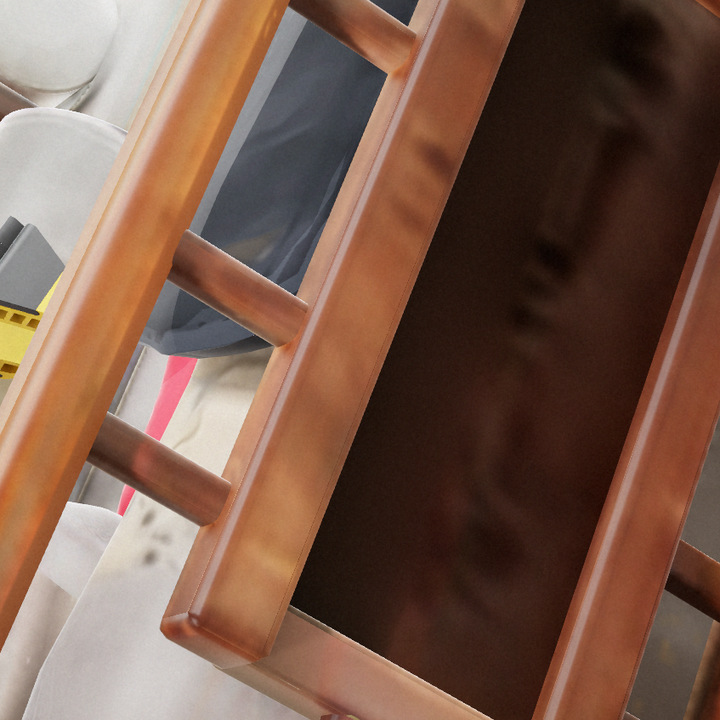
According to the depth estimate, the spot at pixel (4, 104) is 81.6in from the camera.
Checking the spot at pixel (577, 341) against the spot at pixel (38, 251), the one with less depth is the spot at pixel (577, 341).
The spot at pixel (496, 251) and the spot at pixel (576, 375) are 2.2in apart.
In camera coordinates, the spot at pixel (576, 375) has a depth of 35.5in.
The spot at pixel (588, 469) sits 35.3in from the camera.
